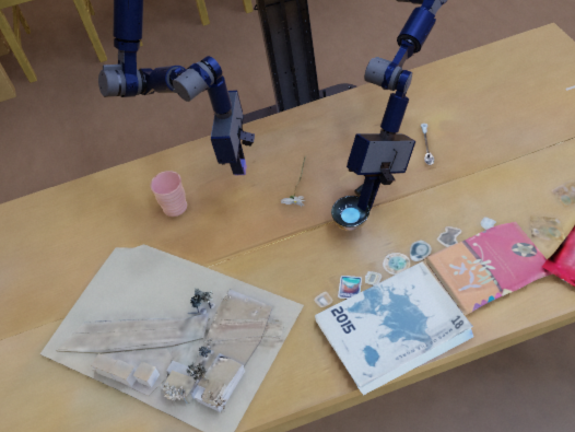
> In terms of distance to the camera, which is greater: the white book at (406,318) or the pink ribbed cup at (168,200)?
The pink ribbed cup
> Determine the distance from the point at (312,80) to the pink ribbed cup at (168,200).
2.6 feet
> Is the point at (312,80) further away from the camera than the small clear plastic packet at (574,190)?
Yes
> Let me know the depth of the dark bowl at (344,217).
5.6 feet
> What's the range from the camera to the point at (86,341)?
5.4 feet
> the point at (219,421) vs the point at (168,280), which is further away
The point at (168,280)
